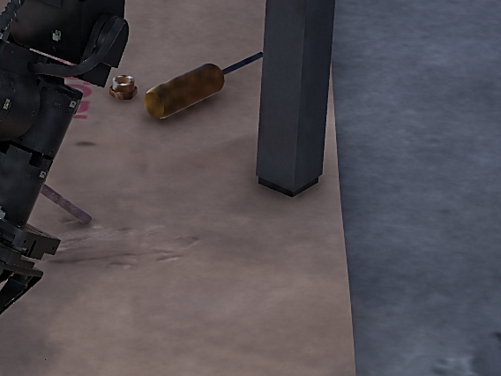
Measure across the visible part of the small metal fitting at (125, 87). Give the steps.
Physical size ≈ 2.6 cm
Opposite edges: (110, 87), (136, 87)
Size in the image = 136 - 110 = 26 px
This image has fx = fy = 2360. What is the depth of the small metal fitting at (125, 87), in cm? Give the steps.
Depth = focal length × physical size / size in the image = 2360 × 2.6 / 26 = 236.0 cm
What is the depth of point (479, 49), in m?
2.470
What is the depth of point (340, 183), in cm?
222.1
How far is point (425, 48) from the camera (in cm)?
247.0
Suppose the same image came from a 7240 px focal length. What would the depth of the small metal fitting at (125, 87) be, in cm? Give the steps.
Depth = focal length × physical size / size in the image = 7240 × 2.6 / 26 = 724.0 cm
